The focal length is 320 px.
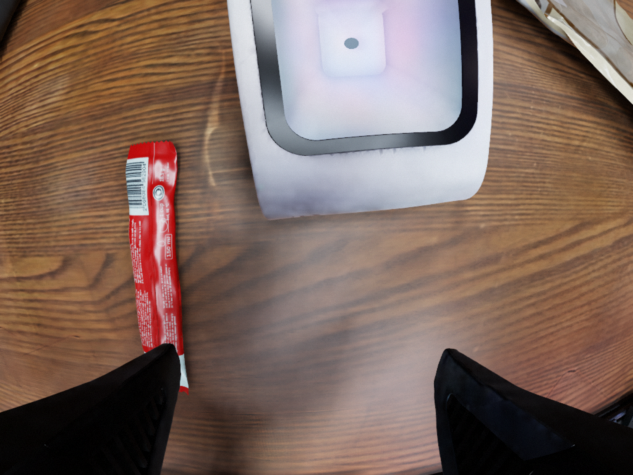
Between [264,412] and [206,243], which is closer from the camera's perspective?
[206,243]

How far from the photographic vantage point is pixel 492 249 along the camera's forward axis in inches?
6.98

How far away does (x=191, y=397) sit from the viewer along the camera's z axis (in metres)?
0.19

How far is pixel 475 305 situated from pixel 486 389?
0.440ft

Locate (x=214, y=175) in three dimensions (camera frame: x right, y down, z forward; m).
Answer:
(-0.054, -0.033, 0.164)

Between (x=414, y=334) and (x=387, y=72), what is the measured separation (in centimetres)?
14.6

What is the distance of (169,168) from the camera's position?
157 millimetres

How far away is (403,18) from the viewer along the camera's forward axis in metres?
0.10

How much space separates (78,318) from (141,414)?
16.0 cm

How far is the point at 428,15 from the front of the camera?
0.09m

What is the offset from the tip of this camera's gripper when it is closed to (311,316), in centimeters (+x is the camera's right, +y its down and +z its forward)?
(0.1, 0.4, 8.5)

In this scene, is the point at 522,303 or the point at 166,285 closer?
the point at 166,285

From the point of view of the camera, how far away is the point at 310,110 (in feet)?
0.36

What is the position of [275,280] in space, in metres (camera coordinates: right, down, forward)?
(-0.023, 0.024, 0.175)

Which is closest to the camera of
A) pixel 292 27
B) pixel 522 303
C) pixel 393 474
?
pixel 292 27

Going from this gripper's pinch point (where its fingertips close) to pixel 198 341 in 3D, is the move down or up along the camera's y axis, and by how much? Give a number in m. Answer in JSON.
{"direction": "down", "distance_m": 0.022}

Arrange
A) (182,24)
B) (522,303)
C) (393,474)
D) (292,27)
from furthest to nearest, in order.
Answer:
(393,474)
(522,303)
(182,24)
(292,27)

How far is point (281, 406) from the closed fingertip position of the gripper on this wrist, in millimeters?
119

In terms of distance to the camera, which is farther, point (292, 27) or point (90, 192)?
point (90, 192)

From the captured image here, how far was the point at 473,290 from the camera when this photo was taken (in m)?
0.18

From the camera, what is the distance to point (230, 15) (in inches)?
3.09

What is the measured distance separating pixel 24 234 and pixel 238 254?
16.6cm

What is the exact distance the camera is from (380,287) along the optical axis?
0.584 ft

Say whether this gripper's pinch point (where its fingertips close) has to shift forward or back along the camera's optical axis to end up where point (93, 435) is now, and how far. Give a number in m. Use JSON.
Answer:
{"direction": "back", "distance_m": 0.051}

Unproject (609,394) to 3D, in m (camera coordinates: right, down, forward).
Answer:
(0.311, 0.167, 0.213)

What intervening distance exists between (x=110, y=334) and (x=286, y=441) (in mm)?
141

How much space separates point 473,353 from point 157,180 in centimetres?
22.1
